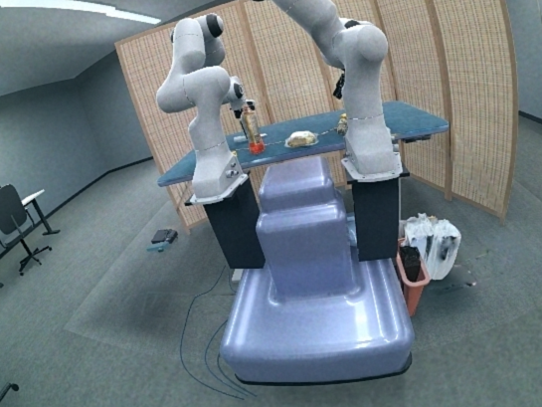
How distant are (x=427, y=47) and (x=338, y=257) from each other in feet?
4.859

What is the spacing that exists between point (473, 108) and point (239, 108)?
1.383 meters

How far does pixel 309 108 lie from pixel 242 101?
74.8cm

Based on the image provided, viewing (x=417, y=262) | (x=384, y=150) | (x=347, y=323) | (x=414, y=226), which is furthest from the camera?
(x=414, y=226)

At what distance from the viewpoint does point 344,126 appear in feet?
3.379

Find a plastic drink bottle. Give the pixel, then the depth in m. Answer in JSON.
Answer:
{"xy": [252, 127], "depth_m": 1.039}

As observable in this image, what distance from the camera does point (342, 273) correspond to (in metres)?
0.714

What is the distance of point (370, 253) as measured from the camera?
2.725 feet

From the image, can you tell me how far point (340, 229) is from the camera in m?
0.641

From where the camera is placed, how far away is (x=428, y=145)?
5.277ft

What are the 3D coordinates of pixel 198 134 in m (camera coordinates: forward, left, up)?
(0.751, 0.224, 0.212)

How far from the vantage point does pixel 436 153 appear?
1.561 m

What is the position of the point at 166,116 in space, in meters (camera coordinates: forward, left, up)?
(1.748, 0.787, 0.651)

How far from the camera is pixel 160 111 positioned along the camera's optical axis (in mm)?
1715

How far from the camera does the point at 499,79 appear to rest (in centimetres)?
86.2

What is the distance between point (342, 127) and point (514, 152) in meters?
1.063

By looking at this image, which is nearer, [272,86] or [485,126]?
[485,126]

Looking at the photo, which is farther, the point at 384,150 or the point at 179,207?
the point at 179,207
